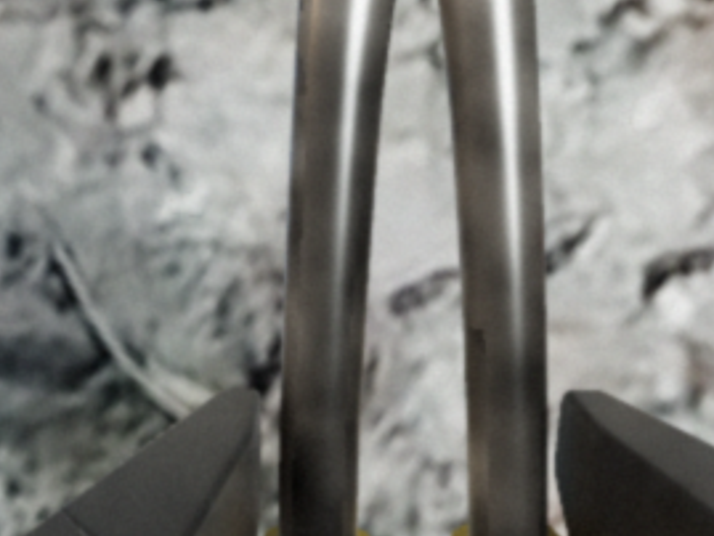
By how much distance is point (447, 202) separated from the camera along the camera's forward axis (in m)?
0.33

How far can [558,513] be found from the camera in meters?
0.33

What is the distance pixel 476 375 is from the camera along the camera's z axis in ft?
0.33

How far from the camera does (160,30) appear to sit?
1.022ft

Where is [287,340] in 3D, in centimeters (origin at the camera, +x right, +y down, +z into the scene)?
(-0.7, 0.7, 9.9)

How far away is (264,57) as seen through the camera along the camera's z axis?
31.6cm

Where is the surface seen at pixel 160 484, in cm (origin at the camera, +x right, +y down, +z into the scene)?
(-1.5, 1.7, 7.9)

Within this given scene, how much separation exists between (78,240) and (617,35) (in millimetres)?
190

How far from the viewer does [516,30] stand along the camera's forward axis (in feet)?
0.31

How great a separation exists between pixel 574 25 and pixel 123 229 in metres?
0.16

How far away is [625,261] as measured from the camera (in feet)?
1.08

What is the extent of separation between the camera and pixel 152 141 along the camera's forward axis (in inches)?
12.72

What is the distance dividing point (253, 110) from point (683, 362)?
6.42 inches

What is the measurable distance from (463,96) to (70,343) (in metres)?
0.28

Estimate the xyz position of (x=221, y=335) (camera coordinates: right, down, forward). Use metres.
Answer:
(-0.045, 0.023, 0.342)

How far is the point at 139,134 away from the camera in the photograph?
12.67 inches
